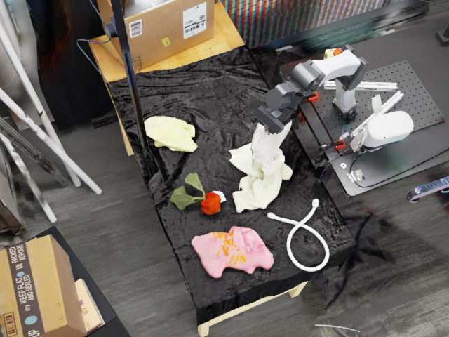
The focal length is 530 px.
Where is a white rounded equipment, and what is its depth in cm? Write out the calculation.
Pixel: (396, 124)
Opposite edges: (351, 141), (412, 121)
Size in the image = √((412 - 351)² + (141 - 121)²) = 64 px
Real size ≈ 21.2 cm
Distance = focal length · real size / size in the image = 530 · 21.2 / 64 = 175.6 cm
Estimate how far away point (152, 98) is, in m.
2.069
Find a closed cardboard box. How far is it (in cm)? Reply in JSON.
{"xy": [26, 285], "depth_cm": 179.0}
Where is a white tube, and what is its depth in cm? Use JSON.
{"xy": [44, 203], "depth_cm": 268.4}
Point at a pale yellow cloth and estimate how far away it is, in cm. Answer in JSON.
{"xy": [161, 130], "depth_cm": 196.9}
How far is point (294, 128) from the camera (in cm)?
307.6
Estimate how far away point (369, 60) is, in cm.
214.4
